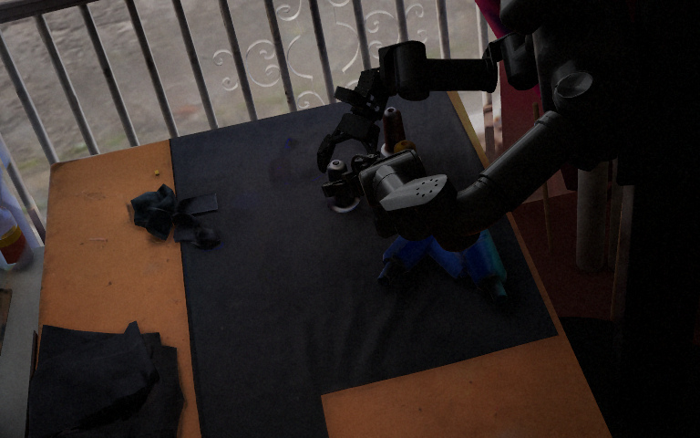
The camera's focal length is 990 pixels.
* **the crumpled black fabric scrap located at x=155, y=220 depth value:** 2.39 metres.
* **the curled black fabric scrap located at x=204, y=235 observed depth:** 2.33 metres.
* **camera distance difference the pale grey cylinders located at x=591, y=237 vs point x=493, y=78:** 0.88 metres.
* **straight-line distance the pale grey cylinders located at x=591, y=237 to the crumpled black fabric scrap located at x=155, y=220:** 1.48 metres.
* **estimated depth of the large blue-teal cylinder located at x=487, y=268:** 2.07 metres.
* **nearer the camera, point x=440, y=234 or point x=161, y=309:** Point x=440, y=234.
